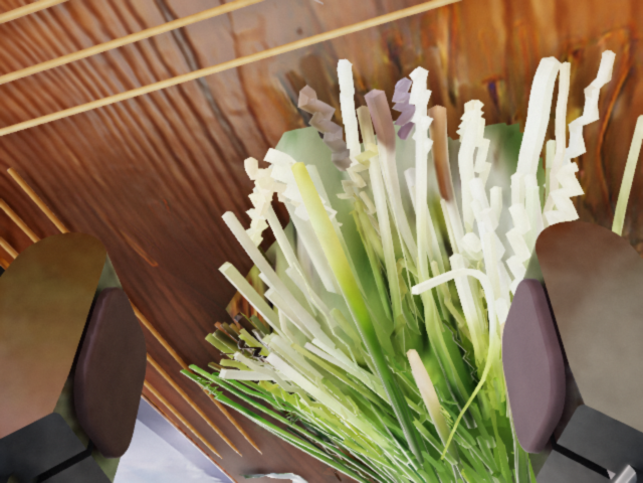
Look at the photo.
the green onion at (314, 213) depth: 13.4 centimeters.
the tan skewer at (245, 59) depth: 16.6 centimeters.
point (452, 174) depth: 18.9 centimeters.
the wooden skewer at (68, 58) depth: 16.6 centimeters.
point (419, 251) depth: 19.4 centimeters.
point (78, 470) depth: 10.8 centimeters.
